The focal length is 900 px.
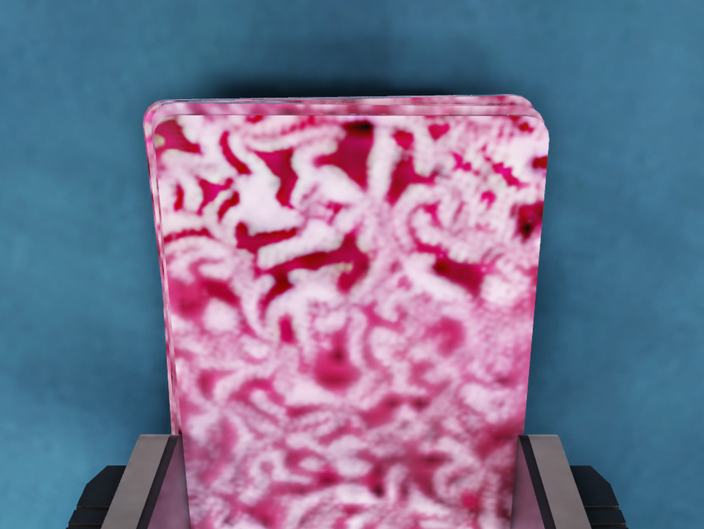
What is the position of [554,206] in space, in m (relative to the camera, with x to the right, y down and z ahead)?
(0.036, -0.010, 0.159)

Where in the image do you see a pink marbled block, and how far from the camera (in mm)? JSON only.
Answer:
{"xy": [377, 420], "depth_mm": 148}

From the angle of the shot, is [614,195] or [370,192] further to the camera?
[614,195]

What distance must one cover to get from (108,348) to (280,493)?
45mm

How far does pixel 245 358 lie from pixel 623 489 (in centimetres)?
8.6

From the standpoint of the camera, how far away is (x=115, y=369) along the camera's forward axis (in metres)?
0.17

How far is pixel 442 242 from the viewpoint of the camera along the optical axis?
5.32 inches

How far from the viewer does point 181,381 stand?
145 millimetres

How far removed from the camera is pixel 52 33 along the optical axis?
0.15 metres

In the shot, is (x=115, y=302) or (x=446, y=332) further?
(x=115, y=302)

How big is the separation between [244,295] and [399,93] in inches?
1.73

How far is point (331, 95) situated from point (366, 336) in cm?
4.2

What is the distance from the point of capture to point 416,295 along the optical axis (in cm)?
13.9

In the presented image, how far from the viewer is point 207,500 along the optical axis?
6.09 inches

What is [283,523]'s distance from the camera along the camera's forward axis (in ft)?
0.51

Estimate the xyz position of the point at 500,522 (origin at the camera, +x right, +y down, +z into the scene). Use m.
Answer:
(0.026, 0.045, 0.156)

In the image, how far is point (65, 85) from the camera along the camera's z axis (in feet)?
0.50
